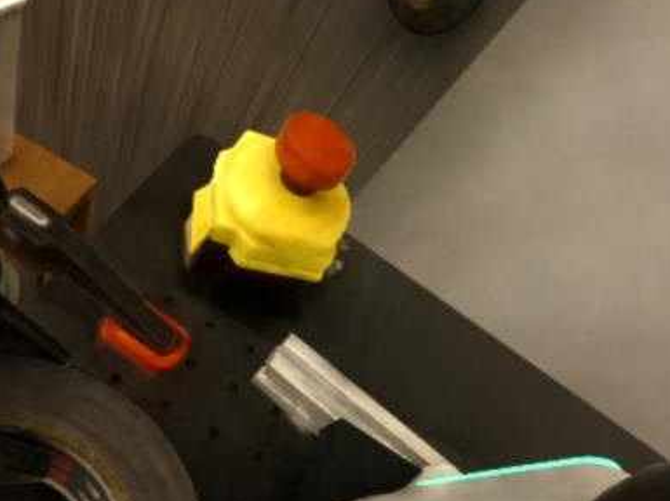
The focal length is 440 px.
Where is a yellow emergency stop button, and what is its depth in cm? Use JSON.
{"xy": [267, 242], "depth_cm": 22.0}
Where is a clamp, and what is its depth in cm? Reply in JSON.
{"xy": [28, 244], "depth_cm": 18.2}
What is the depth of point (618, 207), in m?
0.62
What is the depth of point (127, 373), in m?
0.20
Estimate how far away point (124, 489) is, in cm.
12.2
